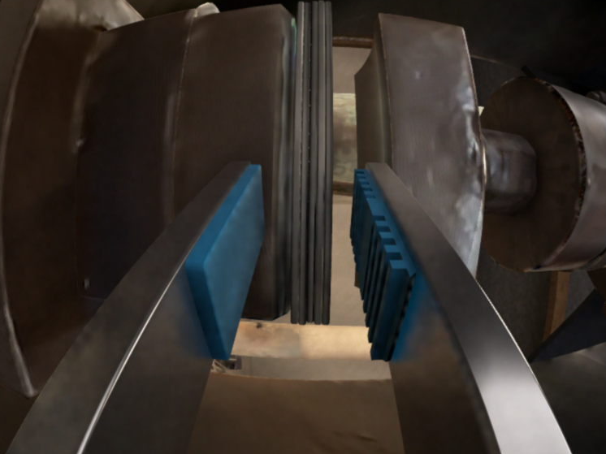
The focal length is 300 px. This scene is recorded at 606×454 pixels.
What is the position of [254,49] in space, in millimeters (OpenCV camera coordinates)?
(-17, -62, 91)

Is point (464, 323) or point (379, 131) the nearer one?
point (464, 323)

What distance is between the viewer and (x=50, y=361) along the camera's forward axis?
0.08 meters

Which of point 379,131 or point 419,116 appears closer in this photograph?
point 419,116

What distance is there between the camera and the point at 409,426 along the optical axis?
0.03 meters

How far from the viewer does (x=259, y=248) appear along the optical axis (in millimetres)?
79

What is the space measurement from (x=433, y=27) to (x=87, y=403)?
0.14 m

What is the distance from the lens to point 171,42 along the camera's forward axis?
0.313ft

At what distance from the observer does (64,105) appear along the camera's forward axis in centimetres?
8.7

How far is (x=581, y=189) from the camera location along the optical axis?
76 mm

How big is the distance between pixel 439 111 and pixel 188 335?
0.10 m

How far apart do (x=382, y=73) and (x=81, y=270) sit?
144mm

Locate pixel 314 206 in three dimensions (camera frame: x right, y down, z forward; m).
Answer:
(0.004, -0.006, 0.092)

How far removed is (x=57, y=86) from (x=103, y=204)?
2.07 inches

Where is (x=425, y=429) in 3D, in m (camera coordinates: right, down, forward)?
(0.014, 0.024, 0.028)

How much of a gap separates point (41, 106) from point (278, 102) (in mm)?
89

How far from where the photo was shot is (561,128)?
3.28 inches

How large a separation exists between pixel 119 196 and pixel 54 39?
2.81 inches

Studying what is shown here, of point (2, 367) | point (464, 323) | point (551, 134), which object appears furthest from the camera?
point (551, 134)

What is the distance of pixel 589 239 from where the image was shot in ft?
0.28

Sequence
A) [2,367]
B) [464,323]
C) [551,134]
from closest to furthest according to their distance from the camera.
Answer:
1. [464,323]
2. [2,367]
3. [551,134]

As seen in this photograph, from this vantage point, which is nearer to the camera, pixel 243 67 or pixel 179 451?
pixel 179 451

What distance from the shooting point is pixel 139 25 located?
0.10m
